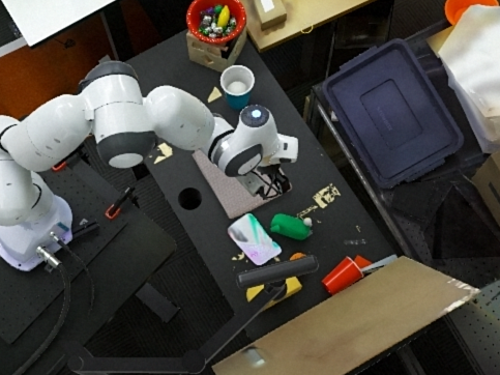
Q: Please tell me how long the dark blue storage bin lid at (384, 104) is. Round it. Reply in plain English.
A: End to end, the dark blue storage bin lid at (384, 104) spans about 40 cm.
Q: Edge to edge, how wide is the dark blue storage bin lid at (384, 104)? Round it. Reply in plain English.
A: The span of the dark blue storage bin lid at (384, 104) from edge to edge is 28 cm.
Q: Which sits closer to the camera, the dark blue storage bin lid at (384, 104) or the large brown sheet at (276, 369), in this frame? Reply in plain English.
A: Checking the dark blue storage bin lid at (384, 104) against the large brown sheet at (276, 369), the one with less depth is the large brown sheet.
Q: How far off is the large brown sheet at (276, 369) from the dark blue storage bin lid at (384, 104)? Round it. Reply in plain English.
A: distance from the dark blue storage bin lid at (384, 104) to the large brown sheet at (276, 369) is roughly 85 cm
